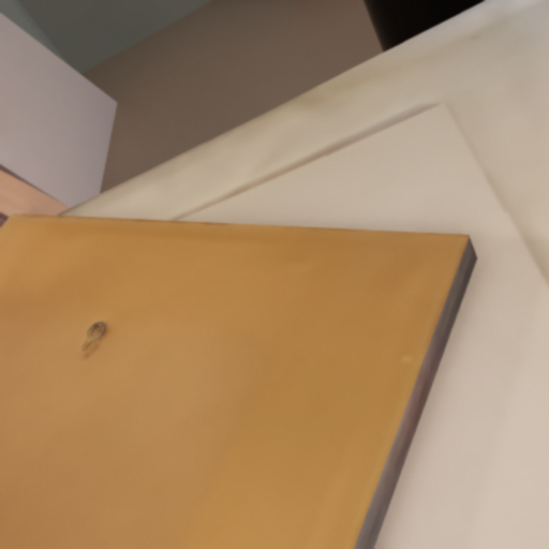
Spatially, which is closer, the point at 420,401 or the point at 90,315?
the point at 420,401

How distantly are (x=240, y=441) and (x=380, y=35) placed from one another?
0.524m

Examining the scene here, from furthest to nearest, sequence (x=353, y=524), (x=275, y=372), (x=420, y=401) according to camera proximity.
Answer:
(x=275, y=372) > (x=420, y=401) > (x=353, y=524)

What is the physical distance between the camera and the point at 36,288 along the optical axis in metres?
0.289

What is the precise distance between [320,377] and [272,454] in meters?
0.026

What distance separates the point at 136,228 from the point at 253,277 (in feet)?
0.269

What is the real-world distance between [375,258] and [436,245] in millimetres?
20

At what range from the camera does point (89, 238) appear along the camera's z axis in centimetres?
29.7

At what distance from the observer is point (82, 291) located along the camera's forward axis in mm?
271

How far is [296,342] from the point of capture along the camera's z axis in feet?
0.644

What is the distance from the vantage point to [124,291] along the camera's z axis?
0.256 metres

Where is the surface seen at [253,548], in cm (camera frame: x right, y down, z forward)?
(-0.5, 7.0, 15.9)

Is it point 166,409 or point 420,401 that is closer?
point 420,401

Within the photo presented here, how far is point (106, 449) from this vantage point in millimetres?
205

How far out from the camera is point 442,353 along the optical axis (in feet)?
0.598

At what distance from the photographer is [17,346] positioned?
0.874 feet

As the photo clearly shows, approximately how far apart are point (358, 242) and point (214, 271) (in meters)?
0.058

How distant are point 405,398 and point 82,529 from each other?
0.345ft

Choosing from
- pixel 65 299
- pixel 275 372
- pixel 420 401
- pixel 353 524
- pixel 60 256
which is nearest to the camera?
pixel 353 524

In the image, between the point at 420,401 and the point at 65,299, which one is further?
the point at 65,299

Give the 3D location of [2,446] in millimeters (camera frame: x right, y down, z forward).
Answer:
(-100, 63, 230)

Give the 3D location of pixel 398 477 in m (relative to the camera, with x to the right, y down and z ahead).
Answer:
(0.033, 0.054, 0.165)

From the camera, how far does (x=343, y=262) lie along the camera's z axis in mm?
209
